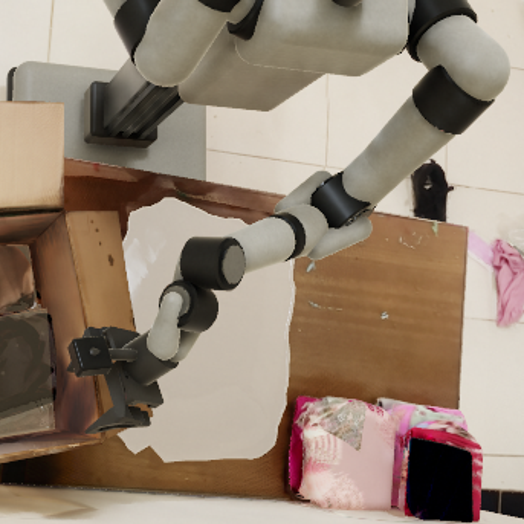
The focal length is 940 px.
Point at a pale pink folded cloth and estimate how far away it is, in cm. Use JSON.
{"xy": [330, 433], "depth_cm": 168.4}
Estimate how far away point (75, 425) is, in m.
1.360
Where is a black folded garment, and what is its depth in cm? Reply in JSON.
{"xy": [436, 471], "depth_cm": 164.7}
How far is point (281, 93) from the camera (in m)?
1.423
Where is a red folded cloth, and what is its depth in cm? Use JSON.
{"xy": [434, 434], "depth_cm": 167.9}
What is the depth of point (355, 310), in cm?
181.5
